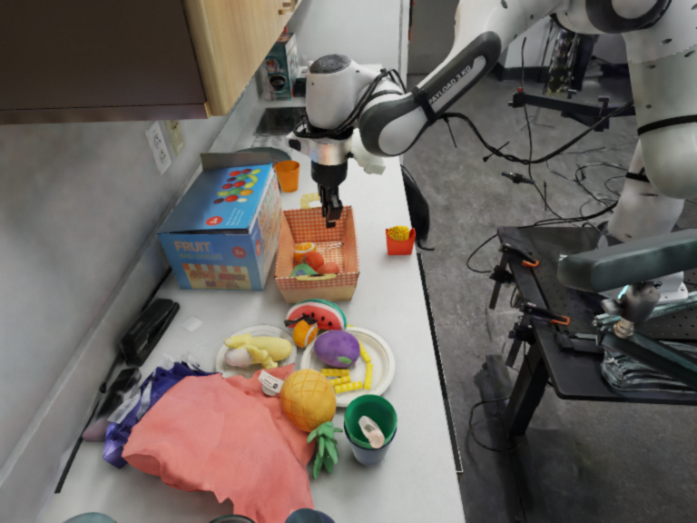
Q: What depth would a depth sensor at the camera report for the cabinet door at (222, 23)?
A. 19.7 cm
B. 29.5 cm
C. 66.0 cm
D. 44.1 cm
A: D
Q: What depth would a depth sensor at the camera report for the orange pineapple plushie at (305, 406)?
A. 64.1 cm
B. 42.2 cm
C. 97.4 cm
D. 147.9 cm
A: A
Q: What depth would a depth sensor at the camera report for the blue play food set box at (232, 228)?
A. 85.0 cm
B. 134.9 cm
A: A
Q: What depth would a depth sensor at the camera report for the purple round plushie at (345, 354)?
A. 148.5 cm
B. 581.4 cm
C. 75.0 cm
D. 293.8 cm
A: C
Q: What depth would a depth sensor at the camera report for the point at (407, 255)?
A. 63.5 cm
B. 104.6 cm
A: B
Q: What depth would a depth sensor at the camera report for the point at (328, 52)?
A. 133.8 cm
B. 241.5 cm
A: B
